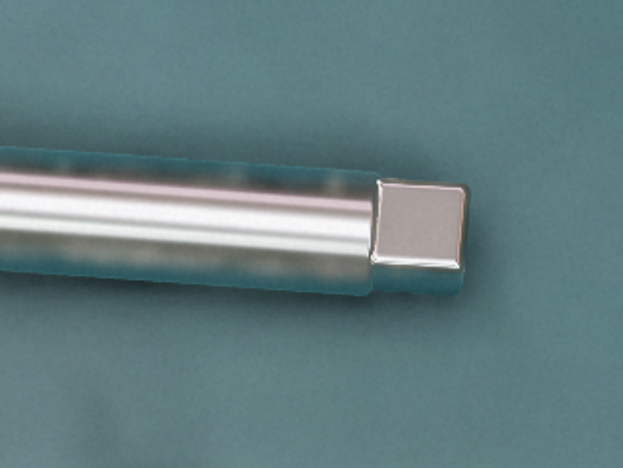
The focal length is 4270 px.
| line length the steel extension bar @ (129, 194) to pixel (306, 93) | 1.0 inches |
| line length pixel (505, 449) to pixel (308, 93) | 1.7 inches |
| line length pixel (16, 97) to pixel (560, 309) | 2.4 inches |
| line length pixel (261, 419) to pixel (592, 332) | 1.4 inches |
